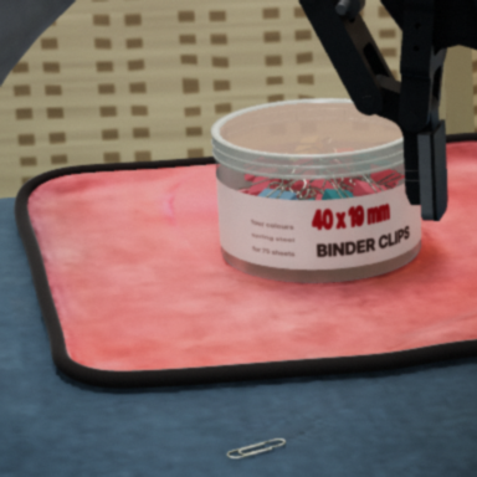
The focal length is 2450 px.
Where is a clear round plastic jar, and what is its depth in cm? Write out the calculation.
Location: (304, 220)
Endpoints: (218, 221), (420, 224)
Size in pixels = √((420 - 218)² + (224 - 221)²) = 202 px
Actual size ≈ 10.2 cm
Distance from the camera = focal length × actual size / size in pixels = 2450 × 10.2 / 202 = 123.7 cm
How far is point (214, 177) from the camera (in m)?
1.378
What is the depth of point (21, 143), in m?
1.970
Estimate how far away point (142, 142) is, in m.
1.974
